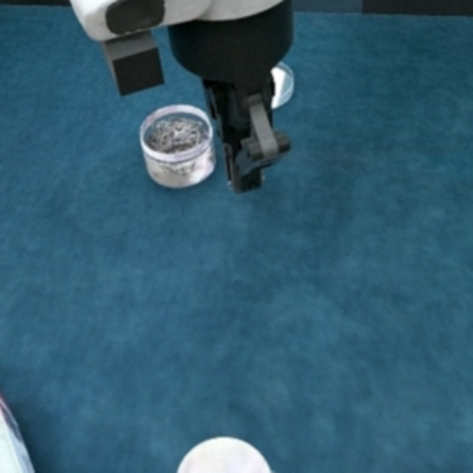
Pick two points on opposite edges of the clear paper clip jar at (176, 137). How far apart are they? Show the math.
True size ≈ 7.0 cm
Edge pixels: (172, 105), (183, 187)
Size in the image = √((183 − 172)² + (187 − 105)²) = 83 px
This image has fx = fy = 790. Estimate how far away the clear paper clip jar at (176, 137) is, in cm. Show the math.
Depth = focal length × true size ÷ size in the image = 790 × 7.0 ÷ 83 = 66.6 cm
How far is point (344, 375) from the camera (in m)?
0.526
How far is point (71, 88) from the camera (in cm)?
75.1
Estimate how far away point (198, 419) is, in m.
0.521
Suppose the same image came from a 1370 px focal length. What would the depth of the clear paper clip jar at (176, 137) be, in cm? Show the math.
Depth = focal length × true size ÷ size in the image = 1370 × 7.0 ÷ 83 = 115.5 cm
